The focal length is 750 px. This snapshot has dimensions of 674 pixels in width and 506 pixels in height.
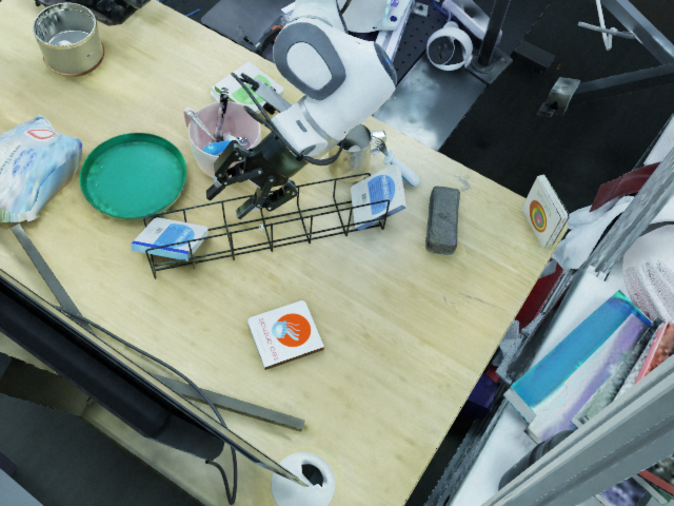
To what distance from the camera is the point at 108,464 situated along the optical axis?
1837mm

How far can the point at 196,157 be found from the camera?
132.0cm

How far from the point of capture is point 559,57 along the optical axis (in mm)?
2631

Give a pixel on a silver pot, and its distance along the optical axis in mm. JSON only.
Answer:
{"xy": [72, 18], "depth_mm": 1476}

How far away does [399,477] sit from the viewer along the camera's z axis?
1118 mm

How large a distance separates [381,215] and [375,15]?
48.4cm

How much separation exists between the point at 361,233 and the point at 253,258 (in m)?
0.20

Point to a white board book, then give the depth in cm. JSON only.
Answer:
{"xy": [551, 215], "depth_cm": 127.6}

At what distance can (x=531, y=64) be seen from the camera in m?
2.53

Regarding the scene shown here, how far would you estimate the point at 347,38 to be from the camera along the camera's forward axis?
106.1 cm

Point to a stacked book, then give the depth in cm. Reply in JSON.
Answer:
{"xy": [534, 385], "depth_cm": 118.2}

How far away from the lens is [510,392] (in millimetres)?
1186

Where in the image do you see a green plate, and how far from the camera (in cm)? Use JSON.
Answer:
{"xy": [127, 179], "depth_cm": 134.9}

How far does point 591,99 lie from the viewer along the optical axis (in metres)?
1.08

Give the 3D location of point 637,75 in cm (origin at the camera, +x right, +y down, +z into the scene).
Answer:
(43.3, -25.5, 108.1)

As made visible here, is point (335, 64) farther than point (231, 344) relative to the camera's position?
No

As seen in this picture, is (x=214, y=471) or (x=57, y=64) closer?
(x=214, y=471)

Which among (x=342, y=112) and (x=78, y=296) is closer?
(x=342, y=112)

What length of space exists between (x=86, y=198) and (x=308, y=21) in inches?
20.58

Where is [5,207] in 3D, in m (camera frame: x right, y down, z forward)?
(-0.552, -0.076, 1.251)

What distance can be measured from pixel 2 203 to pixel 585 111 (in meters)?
1.92

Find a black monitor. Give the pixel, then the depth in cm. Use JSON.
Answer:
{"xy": [24, 316], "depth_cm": 78.4}
